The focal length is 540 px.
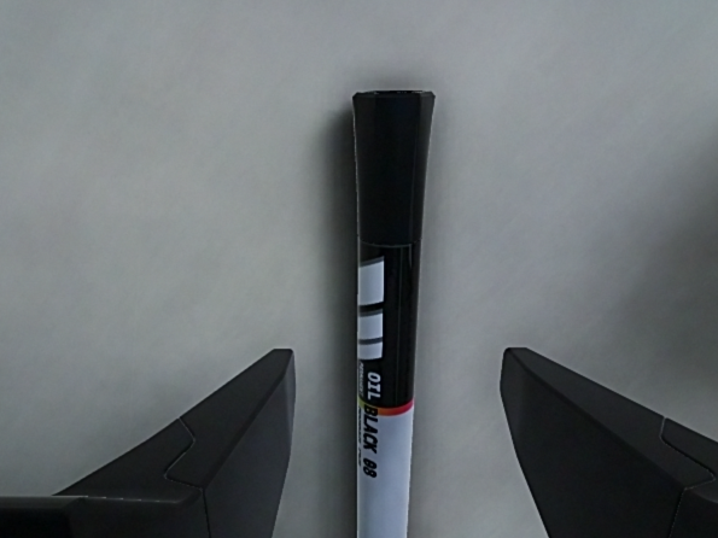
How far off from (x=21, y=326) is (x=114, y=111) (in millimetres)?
63

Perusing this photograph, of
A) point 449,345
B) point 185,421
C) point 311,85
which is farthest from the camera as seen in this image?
point 449,345

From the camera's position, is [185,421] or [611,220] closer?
[185,421]

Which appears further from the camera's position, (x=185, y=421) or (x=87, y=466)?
(x=87, y=466)

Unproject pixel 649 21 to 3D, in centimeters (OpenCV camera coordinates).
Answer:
(6.1, -5.2, 12.0)

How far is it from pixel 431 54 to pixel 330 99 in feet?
0.08

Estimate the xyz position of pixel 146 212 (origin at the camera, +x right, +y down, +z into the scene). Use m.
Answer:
(-0.051, -0.014, 0.131)

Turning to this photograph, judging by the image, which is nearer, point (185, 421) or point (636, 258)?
point (185, 421)

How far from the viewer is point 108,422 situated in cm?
15.0

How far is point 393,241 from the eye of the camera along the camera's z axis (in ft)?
0.39

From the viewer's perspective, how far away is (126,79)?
12.0 cm

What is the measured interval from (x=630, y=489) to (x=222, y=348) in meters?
0.10

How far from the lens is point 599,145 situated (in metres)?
0.13

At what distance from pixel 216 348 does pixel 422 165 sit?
2.83 inches

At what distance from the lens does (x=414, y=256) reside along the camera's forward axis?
122mm

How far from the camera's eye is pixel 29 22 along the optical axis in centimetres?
11.6

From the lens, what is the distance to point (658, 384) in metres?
0.15

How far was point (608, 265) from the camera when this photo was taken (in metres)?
0.14

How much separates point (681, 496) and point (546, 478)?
3.2 cm

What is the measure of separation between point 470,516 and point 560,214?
0.312 feet

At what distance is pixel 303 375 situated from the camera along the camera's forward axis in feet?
0.48

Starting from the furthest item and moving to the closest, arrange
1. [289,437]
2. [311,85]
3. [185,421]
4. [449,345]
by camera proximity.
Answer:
1. [449,345]
2. [311,85]
3. [289,437]
4. [185,421]

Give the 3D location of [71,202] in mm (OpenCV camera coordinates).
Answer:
(-69, -16, 129)
